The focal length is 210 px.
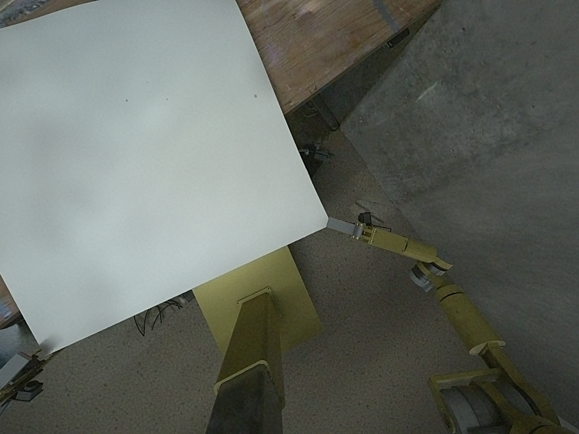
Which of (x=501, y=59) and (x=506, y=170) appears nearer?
(x=501, y=59)

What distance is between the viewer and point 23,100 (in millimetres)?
433

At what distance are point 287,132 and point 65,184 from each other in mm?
460

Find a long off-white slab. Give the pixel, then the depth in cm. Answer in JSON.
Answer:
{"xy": [50, 117], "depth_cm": 43.7}

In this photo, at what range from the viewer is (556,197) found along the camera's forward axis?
62.6 centimetres

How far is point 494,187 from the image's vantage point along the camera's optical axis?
0.774 m

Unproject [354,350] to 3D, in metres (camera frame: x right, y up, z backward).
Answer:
(0.437, -0.888, -1.390)

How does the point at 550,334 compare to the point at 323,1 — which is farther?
the point at 550,334

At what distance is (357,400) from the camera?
54.62 inches

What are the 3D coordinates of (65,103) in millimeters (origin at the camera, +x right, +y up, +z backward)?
(-439, 224, -439)

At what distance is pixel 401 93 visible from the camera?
2.786 feet

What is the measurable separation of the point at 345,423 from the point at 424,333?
0.795 m

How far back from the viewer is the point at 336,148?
4.586ft

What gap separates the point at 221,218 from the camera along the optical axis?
0.472 m

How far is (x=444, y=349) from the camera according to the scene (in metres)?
1.446

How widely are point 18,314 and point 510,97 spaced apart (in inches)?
51.27

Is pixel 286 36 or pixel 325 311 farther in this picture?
pixel 325 311

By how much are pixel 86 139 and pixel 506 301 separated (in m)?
1.873
